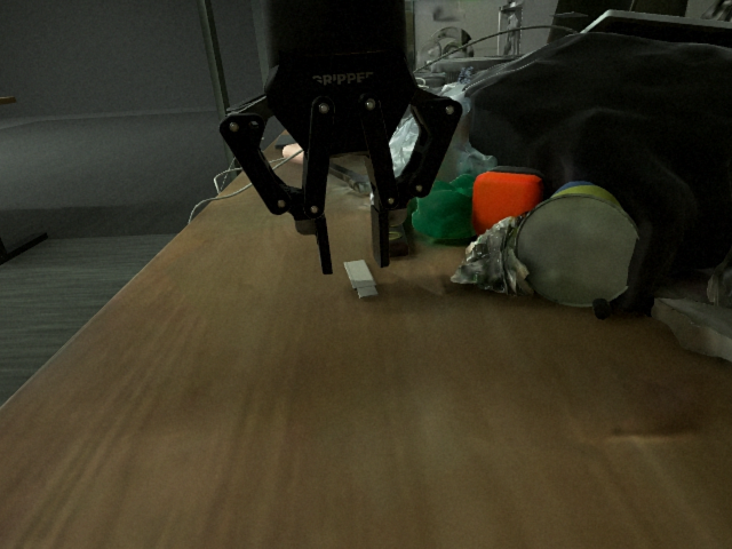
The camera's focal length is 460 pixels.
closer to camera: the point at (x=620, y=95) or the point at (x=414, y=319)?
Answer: point at (x=414, y=319)
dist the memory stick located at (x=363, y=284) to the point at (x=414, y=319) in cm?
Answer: 5.3
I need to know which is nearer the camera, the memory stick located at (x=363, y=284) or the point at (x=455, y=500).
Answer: point at (x=455, y=500)
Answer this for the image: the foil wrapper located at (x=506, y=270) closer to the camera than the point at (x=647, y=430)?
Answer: no
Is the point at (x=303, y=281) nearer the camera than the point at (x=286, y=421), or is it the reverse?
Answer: point at (x=286, y=421)
